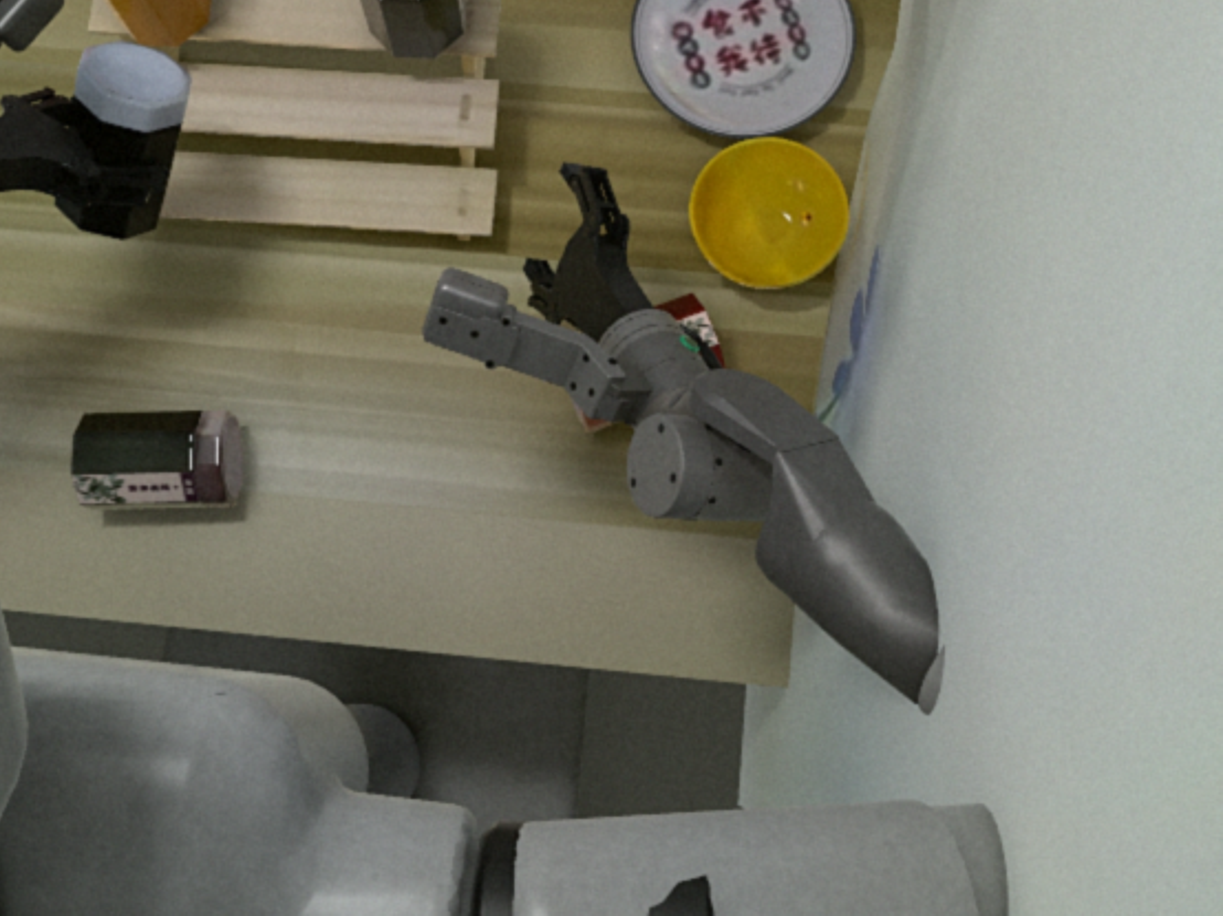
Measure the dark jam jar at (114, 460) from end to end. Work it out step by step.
True size: about 9.1 cm
Edge pixels: (70, 462), (193, 458)
Size in pixels = sqrt((193 - 70)^2 + (462 - 458)^2) = 123 px
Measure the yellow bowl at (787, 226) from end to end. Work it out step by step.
True size: about 12.2 cm
Edge pixels: (697, 177), (840, 249)
Size in pixels = sqrt((840 - 697)^2 + (249 - 177)^2) = 160 px
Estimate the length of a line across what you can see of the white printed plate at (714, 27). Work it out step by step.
True size: about 18.0 cm
Edge pixels: (631, 35), (855, 35)
Size in pixels = 855 - 631 = 224 px
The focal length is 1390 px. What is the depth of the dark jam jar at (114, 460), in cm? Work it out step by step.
Depth = focal length * true size / size in pixels = 1390 * 9.1 / 123 = 102.8 cm
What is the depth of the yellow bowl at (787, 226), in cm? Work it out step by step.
Depth = focal length * true size / size in pixels = 1390 * 12.2 / 160 = 106.0 cm
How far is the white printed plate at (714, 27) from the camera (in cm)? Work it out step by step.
Depth = focal length * true size / size in pixels = 1390 * 18.0 / 224 = 111.7 cm
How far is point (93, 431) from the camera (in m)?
1.03
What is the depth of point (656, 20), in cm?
113.4
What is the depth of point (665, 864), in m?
0.50
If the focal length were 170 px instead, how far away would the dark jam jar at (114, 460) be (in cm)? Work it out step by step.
Depth = focal length * true size / size in pixels = 170 * 9.1 / 123 = 12.6 cm
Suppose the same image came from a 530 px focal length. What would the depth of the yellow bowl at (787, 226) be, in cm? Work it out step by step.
Depth = focal length * true size / size in pixels = 530 * 12.2 / 160 = 40.4 cm
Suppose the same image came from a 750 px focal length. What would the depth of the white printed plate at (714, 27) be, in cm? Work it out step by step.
Depth = focal length * true size / size in pixels = 750 * 18.0 / 224 = 60.3 cm
